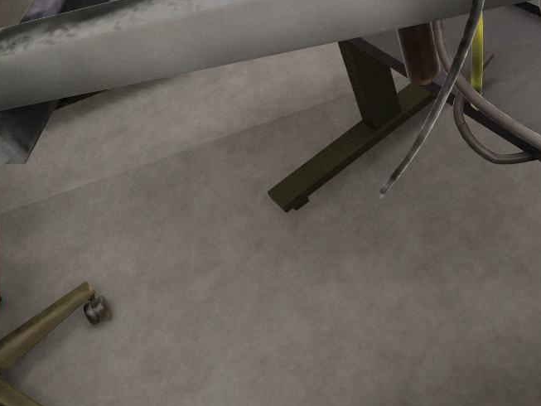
Input: Give the 3D distance separating the surface at (451, 297) and the surface at (434, 175). [metres]
Output: 0.33 metres
Input: Estimate the camera's range to the surface at (291, 215). [metres]
Output: 1.74 metres
Input: Between the surface at (434, 175) and the surface at (441, 331), which is further from where the shot was taken?
Output: The surface at (434, 175)
Input: How far into the scene is the surface at (405, 242), counting from the camera? [metres]
Output: 1.58 metres
Input: How far does the camera sit from the surface at (504, 181)? [metres]
Output: 1.60 metres
